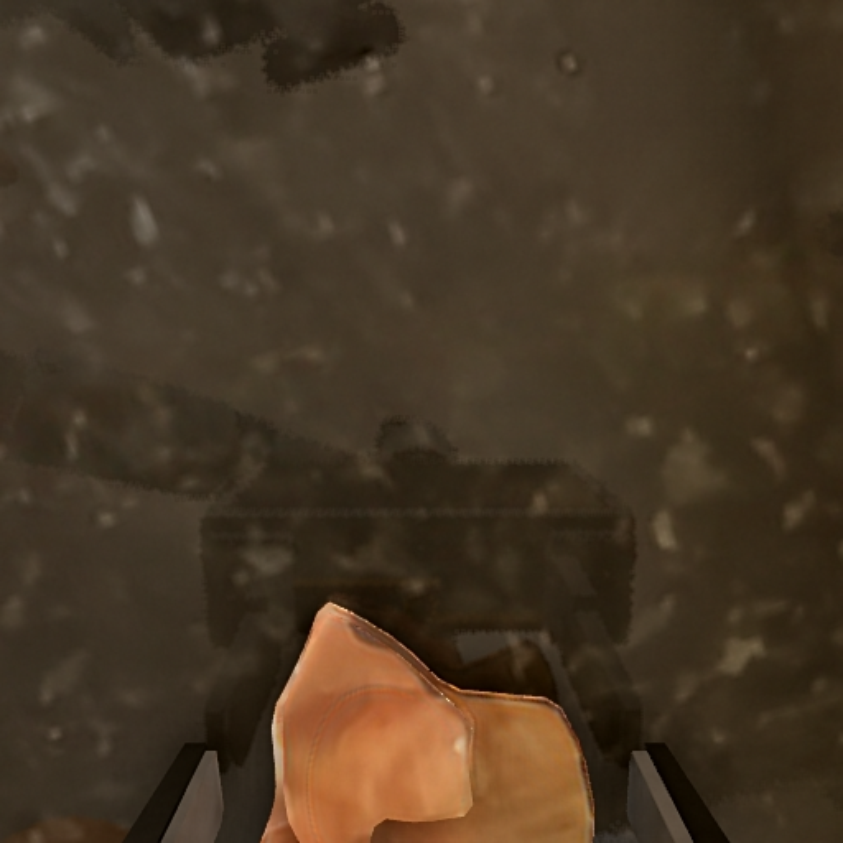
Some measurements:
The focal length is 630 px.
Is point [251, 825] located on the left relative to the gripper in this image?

yes

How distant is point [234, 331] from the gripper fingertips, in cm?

It's 9.3 centimetres.

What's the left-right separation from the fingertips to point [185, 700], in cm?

4.8 centimetres to the left, approximately.

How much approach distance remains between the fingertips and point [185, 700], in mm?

I'd say 7 millimetres.

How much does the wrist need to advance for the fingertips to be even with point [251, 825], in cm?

Around 0.6 centimetres to go.

